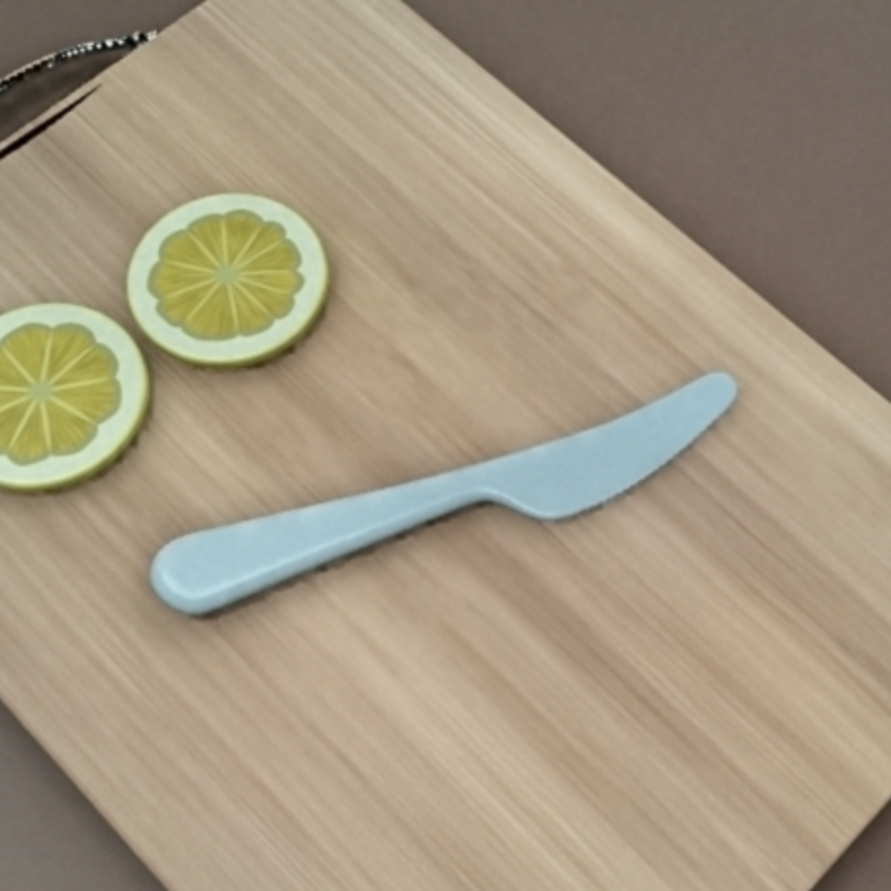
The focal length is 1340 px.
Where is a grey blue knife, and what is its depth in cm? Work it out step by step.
Position in the image: (267, 545)
Edge pixels: (156, 594), (712, 422)
Size in pixels = sqrt((712 - 156)**2 + (594 - 422)**2) = 582 px
True size ~ 16.2 cm
Distance from the camera = focal length * true size / size in pixels = 1340 * 16.2 / 582 = 37.3 cm
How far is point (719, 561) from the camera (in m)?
0.379
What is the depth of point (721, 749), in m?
0.358
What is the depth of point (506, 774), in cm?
35.4
